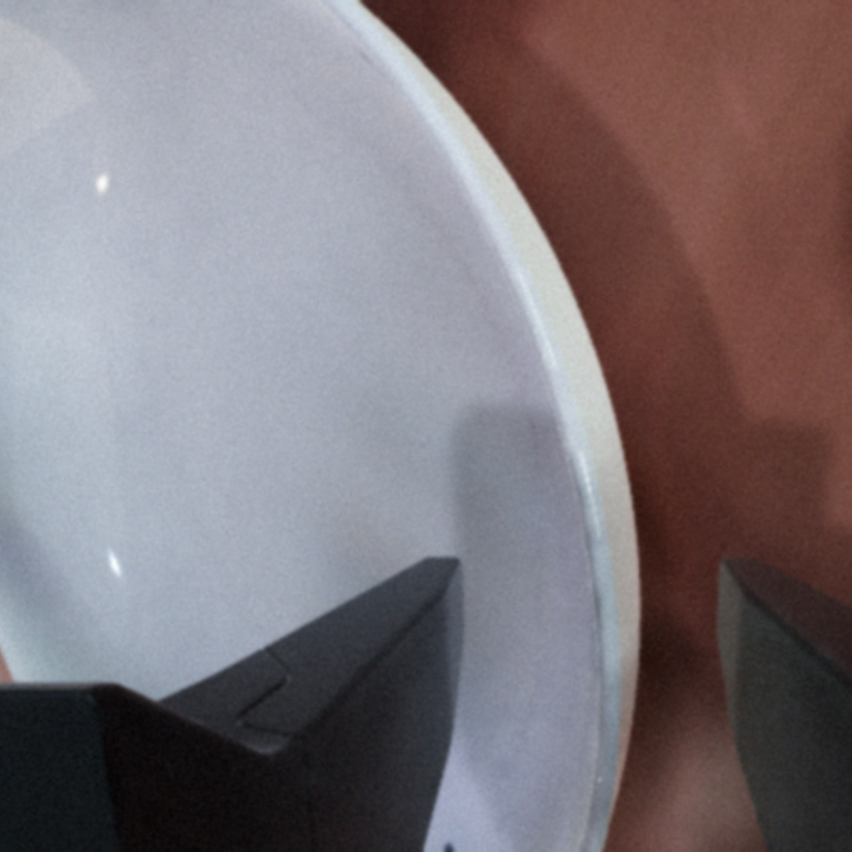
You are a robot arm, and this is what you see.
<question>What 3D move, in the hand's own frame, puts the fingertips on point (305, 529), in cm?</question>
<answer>Move the gripper 5.3 centimetres left, 2.0 centimetres down and 6.9 centimetres forward.</answer>
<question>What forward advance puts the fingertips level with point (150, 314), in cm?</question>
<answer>Around 9.3 centimetres forward.</answer>
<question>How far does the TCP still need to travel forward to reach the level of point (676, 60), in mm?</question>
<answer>About 28 millimetres.</answer>
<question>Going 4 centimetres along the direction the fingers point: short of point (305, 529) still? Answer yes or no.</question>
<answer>Yes</answer>
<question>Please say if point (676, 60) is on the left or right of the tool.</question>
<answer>Point (676, 60)? right.</answer>
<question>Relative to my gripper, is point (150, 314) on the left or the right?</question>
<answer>From what I can see, left.</answer>
